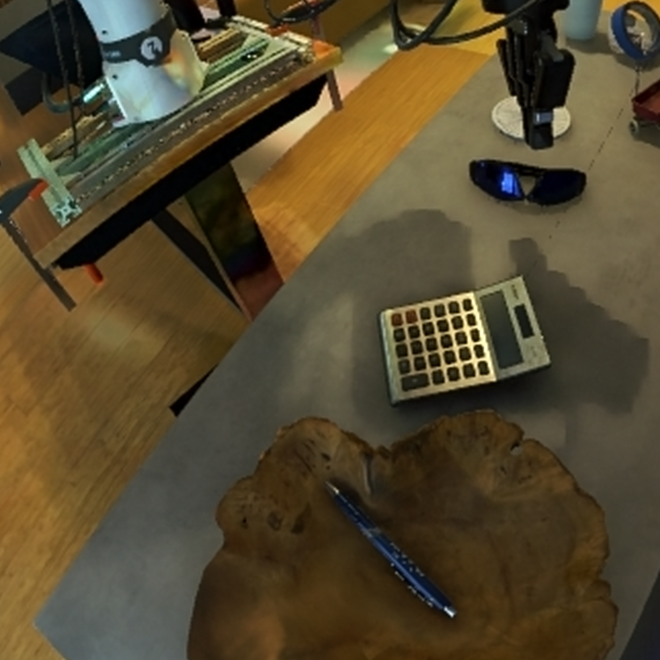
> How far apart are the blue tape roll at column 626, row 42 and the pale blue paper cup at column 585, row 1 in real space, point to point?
approx 93 mm
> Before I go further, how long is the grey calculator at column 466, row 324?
Somewhere around 144 mm.
